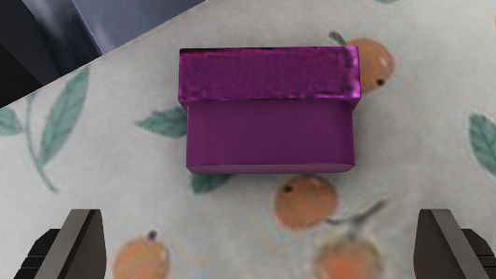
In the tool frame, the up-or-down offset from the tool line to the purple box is 9 mm up.
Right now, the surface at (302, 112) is 48 mm from the gripper tips.
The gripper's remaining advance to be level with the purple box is 38 mm.
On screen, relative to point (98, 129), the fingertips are lower.
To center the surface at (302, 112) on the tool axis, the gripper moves 15 mm to the right and 15 mm up.
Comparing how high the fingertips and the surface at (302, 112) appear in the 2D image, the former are lower.
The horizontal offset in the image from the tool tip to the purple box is 9 mm to the right.
